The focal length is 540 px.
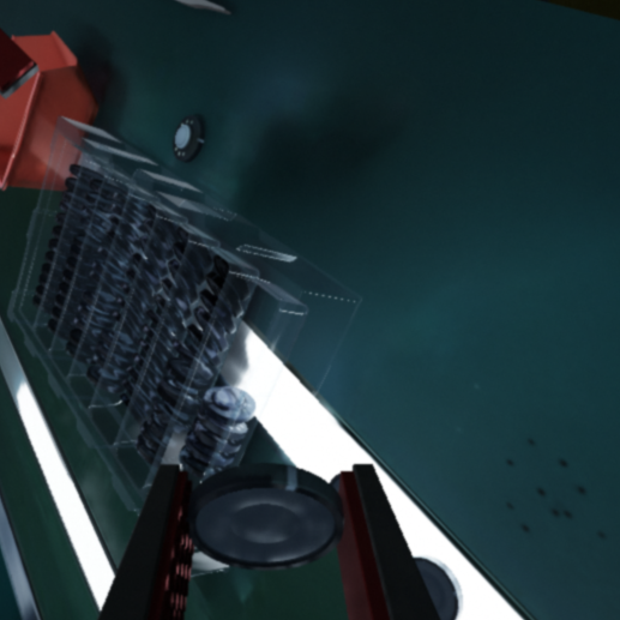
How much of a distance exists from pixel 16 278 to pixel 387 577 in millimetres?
708

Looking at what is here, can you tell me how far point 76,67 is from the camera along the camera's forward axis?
524 mm

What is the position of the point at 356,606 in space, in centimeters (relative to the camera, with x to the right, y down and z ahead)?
(0.9, 5.8, 10.1)

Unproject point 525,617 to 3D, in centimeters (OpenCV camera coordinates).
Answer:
(9.6, 13.9, 24.1)

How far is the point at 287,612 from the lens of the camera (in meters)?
0.33

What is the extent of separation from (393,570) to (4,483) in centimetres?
70.1

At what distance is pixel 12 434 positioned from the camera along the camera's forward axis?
0.64 meters

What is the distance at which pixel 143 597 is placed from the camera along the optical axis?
86 millimetres

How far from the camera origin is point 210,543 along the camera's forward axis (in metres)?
0.12

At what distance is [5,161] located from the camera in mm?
587

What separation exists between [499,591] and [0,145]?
644 millimetres

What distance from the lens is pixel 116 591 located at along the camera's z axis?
0.286ft

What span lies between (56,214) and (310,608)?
425mm

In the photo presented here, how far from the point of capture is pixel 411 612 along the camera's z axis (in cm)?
8.8

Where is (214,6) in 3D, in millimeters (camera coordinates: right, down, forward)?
(-75, -227, 434)

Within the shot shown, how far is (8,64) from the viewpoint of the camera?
0.27 meters

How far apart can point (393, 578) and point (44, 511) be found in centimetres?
58.6
